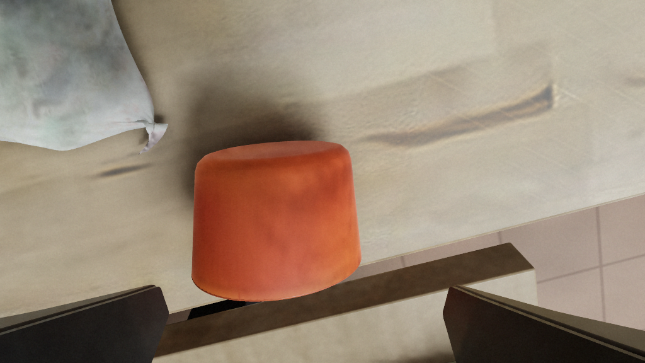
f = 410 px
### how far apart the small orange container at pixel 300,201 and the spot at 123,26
4.6 inches.

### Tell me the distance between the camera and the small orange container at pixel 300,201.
5.6 inches.

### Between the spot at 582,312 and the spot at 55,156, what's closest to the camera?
The spot at 55,156.

